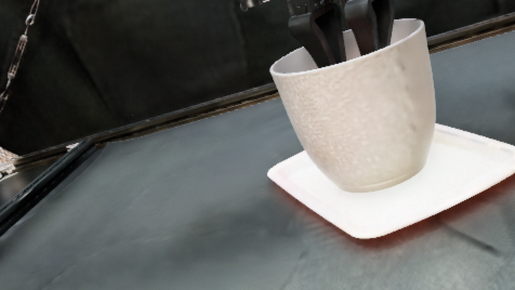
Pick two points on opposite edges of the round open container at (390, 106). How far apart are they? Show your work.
Actual size ≈ 11.0 cm
Opposite edges: (297, 135), (433, 85)
Size in the image = sqrt((433 - 297)^2 + (135 - 85)^2) = 145 px
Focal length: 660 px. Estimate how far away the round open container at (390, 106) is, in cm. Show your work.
Distance = focal length * actual size / size in the image = 660 * 11.0 / 145 = 50.1 cm
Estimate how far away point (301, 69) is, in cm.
56.5
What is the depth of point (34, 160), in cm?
102.7
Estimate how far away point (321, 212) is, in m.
0.496
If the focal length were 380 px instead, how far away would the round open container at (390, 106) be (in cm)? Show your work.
Distance = focal length * actual size / size in the image = 380 * 11.0 / 145 = 28.8 cm
